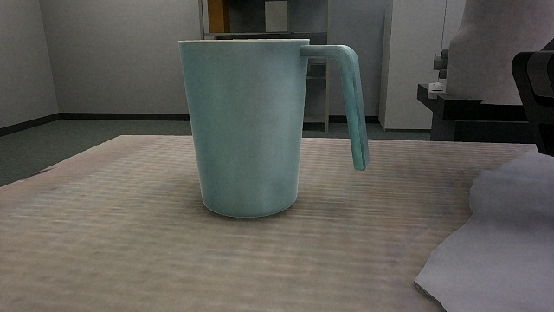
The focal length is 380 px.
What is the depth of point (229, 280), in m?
0.174
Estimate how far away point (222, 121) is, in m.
0.212
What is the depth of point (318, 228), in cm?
22.1
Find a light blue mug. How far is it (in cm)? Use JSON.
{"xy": [225, 111], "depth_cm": 20.9}
